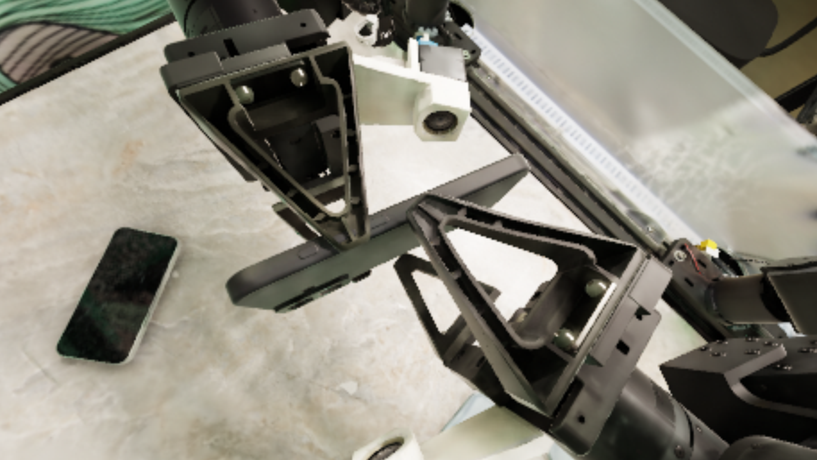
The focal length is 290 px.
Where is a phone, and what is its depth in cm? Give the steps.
Position in the image: (126, 301)
Opposite edges: (87, 281), (151, 313)
Apparent size = √((151 − 87)² + (313 − 281)²) = 72 px
Physical size ≈ 7.7 cm
Depth = focal length × physical size / apparent size = 290 × 7.7 / 72 = 31.0 cm
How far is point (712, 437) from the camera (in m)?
0.132
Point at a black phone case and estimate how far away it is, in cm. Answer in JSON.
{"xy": [390, 230], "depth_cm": 12.0}
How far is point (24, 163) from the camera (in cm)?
34.5
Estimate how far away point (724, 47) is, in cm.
102.0
